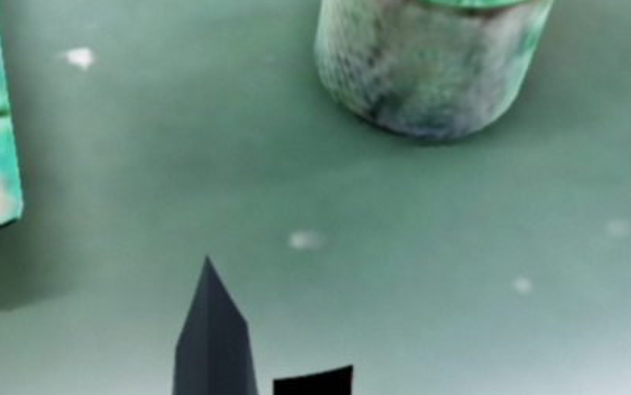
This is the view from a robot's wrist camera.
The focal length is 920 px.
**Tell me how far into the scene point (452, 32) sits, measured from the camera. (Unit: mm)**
209mm

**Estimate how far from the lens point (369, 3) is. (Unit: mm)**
212mm

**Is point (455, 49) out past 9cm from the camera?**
yes

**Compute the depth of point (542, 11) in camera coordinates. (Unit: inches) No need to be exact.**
9in

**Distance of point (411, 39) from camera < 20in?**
yes

